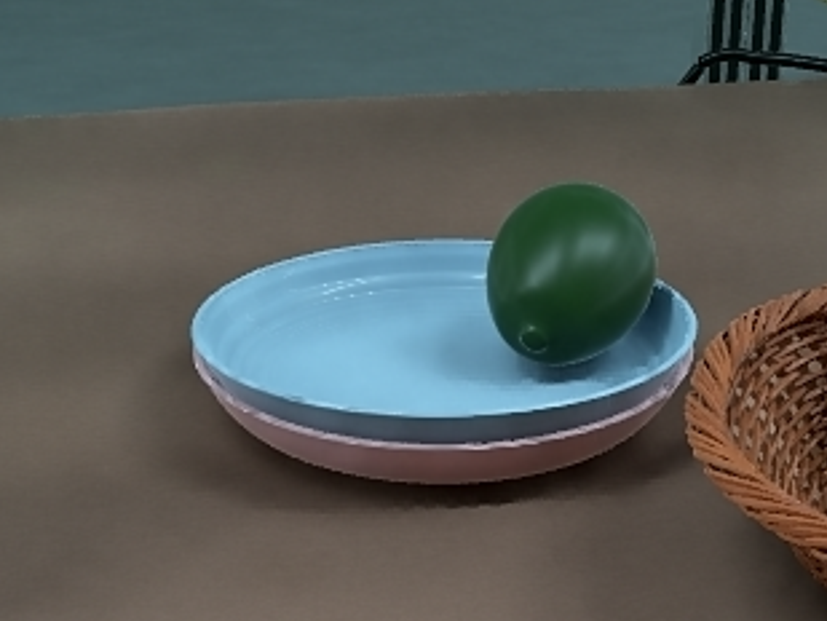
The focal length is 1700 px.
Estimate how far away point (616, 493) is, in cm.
61.7
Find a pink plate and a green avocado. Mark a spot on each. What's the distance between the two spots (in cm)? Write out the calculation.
Pink plate: at (475, 459), depth ≈ 59.6 cm
Green avocado: at (547, 290), depth ≈ 65.0 cm
Offset in the image plane ≈ 6.8 cm
Depth offset = 65.0 − 59.6 = 5.4 cm
Straight-line distance = √(offset in the image plane² + depth offset²) = √(6.8² + 5.4²) = 8.7 cm
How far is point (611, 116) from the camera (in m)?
1.06
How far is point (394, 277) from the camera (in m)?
0.76
